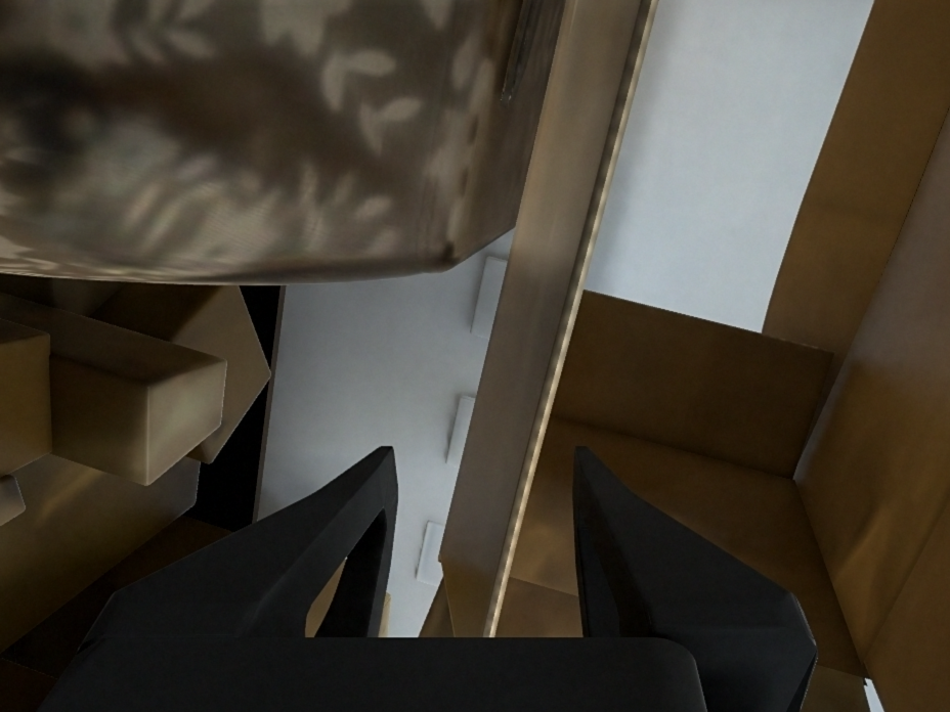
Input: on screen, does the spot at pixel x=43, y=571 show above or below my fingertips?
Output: below
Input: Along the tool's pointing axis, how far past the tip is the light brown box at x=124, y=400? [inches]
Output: around 10 in
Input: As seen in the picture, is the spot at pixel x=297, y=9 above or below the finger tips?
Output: above
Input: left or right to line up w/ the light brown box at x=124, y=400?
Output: left
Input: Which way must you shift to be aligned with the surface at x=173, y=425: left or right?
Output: left
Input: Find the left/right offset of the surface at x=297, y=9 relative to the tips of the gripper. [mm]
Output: left: 64 mm
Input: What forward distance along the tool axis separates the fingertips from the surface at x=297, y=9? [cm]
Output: around 13 cm
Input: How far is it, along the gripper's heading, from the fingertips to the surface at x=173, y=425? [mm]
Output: around 270 mm
